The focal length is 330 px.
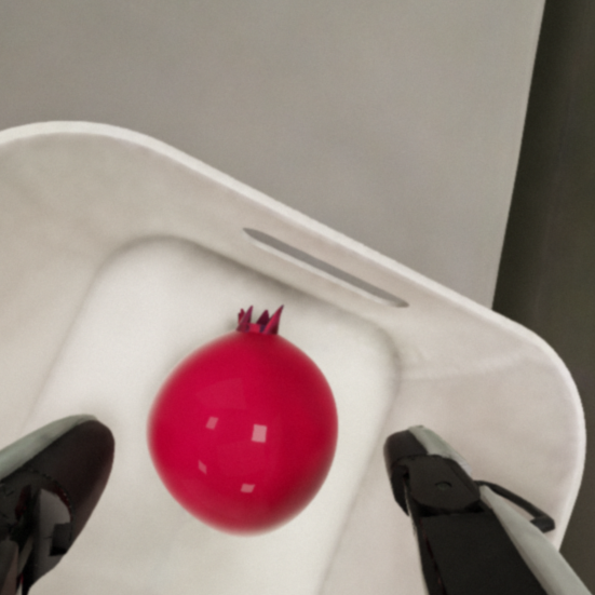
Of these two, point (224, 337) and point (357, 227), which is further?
point (357, 227)

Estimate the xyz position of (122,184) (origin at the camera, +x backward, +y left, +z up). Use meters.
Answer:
(-0.100, 0.055, 0.036)

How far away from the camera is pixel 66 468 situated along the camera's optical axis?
0.287ft

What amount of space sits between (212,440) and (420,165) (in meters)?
0.19

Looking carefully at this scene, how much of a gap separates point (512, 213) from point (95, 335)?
506 millimetres

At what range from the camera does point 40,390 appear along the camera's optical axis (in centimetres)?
14.7

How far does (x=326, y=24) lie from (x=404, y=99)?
0.202 ft

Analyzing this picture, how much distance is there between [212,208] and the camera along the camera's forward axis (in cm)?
10.2

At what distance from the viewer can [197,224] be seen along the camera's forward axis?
0.419 feet

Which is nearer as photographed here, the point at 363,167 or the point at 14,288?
the point at 14,288

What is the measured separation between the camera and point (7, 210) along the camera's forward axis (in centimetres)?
8.5

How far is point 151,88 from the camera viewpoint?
6.34 inches

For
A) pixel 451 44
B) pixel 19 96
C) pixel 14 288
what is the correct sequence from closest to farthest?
pixel 14 288 < pixel 19 96 < pixel 451 44

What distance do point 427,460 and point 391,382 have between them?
0.340 feet

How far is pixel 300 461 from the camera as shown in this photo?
0.11 metres

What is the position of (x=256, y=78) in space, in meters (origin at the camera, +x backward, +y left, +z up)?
(-0.175, 0.023, 0.120)

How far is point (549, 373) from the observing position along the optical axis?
0.12 m
